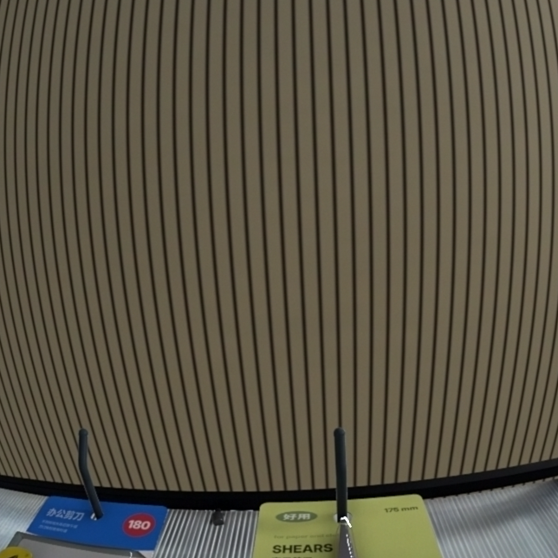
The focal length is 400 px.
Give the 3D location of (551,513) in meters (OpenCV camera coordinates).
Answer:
(0.333, 0.280, 0.348)

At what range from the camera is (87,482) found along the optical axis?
0.568ft

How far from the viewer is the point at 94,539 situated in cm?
15.8

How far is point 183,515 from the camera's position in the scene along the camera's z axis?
0.438m

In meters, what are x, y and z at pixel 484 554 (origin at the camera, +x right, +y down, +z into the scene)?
(0.218, 0.292, 0.316)

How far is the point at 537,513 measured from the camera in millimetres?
355

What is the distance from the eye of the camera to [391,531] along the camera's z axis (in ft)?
0.493

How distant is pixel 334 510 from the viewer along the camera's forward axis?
6.68 inches

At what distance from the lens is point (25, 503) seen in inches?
17.48

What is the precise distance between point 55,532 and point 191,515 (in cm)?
32.3

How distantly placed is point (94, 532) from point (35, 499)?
0.440 meters

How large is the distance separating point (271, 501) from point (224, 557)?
9.5cm

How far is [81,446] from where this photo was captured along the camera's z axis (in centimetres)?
17.7

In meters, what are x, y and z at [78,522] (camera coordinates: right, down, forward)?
(-0.113, 0.124, 0.169)

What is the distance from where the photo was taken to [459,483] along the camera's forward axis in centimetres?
41.3
